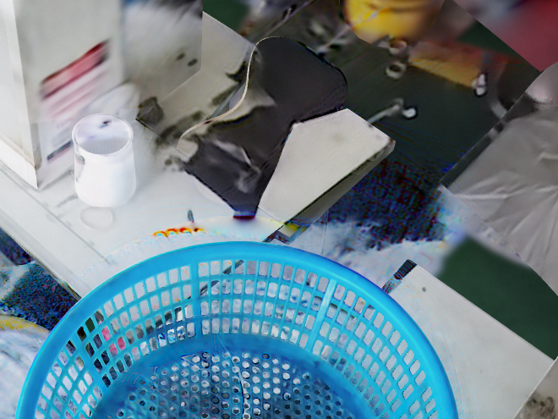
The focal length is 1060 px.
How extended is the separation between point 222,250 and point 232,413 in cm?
21.8

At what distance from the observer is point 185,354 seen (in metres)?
1.461

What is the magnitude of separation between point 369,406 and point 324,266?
7.86 inches

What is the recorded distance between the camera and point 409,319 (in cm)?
137.7

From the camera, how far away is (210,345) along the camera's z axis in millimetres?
1474

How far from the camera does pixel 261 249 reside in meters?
1.434

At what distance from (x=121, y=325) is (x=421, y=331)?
0.395 meters

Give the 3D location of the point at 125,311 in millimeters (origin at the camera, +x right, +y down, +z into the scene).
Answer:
(-203, 136, 1395)

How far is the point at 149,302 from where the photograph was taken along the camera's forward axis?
1414 mm

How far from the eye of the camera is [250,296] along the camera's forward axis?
146.2 centimetres

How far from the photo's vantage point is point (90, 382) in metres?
1.906

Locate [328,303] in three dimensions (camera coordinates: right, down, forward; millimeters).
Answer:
(68, 128, 1444)

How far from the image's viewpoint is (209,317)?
1.466m

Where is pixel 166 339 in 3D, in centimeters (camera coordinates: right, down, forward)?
(-15.5, 18.0, 145.6)

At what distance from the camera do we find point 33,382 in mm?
1268

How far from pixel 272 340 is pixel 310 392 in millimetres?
95
